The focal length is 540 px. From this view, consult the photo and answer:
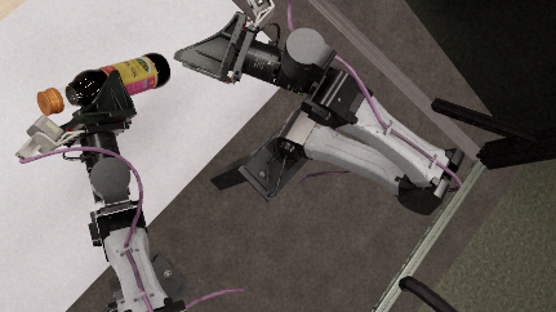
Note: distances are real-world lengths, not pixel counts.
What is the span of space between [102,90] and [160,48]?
327 millimetres

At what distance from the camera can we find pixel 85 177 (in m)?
1.051

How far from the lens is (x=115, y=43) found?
1.108 meters

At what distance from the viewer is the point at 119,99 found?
86.0cm

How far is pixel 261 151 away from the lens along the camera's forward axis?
1155mm

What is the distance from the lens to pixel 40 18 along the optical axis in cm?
106.5

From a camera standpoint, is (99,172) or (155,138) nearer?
(99,172)

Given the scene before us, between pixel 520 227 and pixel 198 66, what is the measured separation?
183.1 cm

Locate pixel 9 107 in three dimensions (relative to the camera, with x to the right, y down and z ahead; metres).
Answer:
(-0.525, -0.095, 1.022)

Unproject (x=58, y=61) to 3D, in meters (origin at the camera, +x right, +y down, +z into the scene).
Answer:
(-0.445, -0.192, 1.065)

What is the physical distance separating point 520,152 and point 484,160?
7.41 inches

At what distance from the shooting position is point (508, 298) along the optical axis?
7.034 ft

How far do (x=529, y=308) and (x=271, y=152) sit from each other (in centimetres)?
154.6

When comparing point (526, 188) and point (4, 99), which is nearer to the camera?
point (4, 99)

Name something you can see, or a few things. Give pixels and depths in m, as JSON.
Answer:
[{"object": "soy sauce bottle", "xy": [151, 72], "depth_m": 0.927}]

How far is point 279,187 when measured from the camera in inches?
45.98

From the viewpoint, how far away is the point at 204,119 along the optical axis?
1.147m

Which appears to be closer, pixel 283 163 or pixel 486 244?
pixel 283 163
